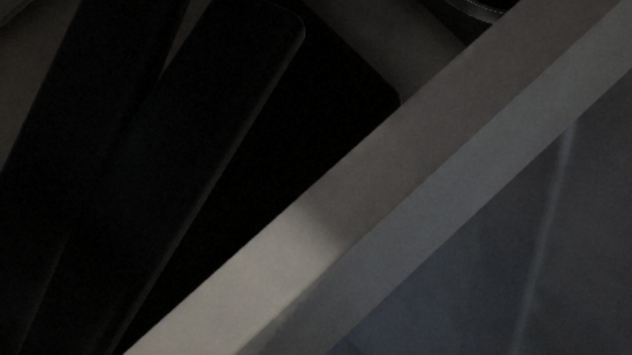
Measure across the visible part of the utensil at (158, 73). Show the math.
True size ≈ 4.5 cm
Edges: (66, 32), (256, 116)
Size in pixels = √((256 − 66)² + (116 − 32)²) = 208 px
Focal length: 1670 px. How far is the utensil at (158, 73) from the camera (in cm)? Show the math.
Depth = focal length × true size / size in pixels = 1670 × 4.5 / 208 = 36.1 cm
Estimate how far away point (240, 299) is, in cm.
29.8
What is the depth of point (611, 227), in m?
0.555
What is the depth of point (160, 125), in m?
0.346
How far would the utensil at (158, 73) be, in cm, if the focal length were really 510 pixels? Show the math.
Depth = focal length × true size / size in pixels = 510 × 4.5 / 208 = 11.0 cm
